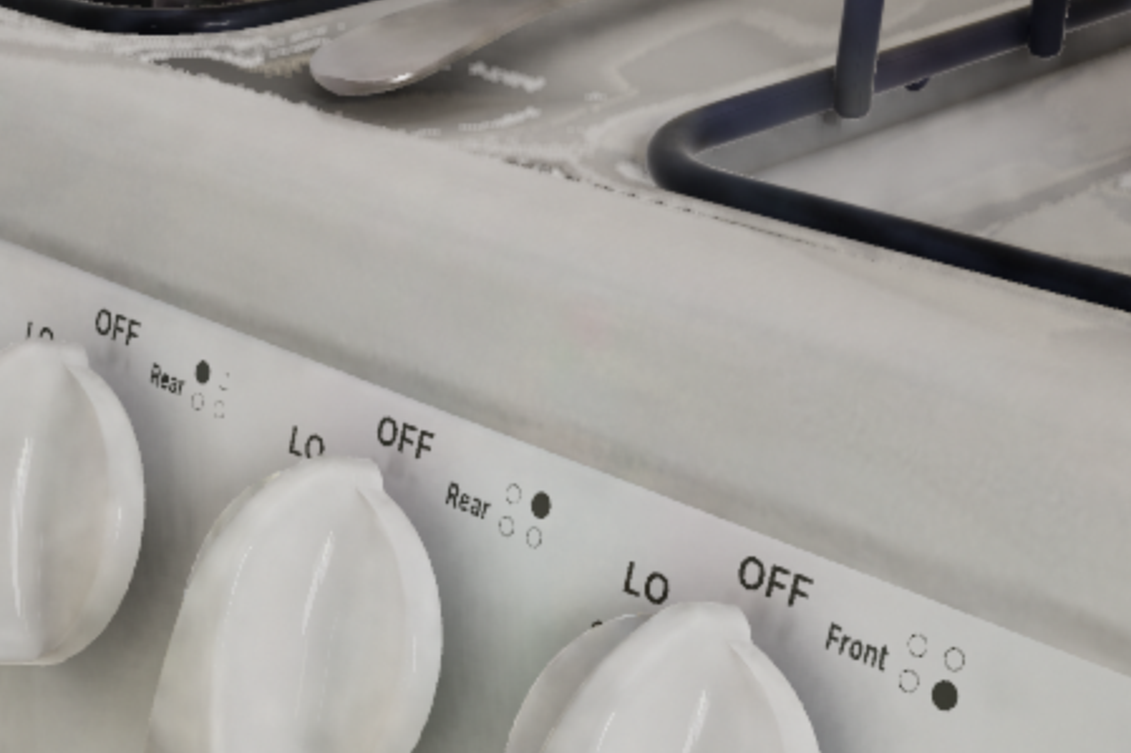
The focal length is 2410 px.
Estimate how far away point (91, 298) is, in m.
0.404
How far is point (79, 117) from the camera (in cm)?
40.8
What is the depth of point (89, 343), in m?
0.405
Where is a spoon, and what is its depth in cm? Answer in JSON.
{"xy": [343, 64], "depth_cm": 39.4}
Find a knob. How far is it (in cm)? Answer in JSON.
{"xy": [44, 447], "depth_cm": 38.5}
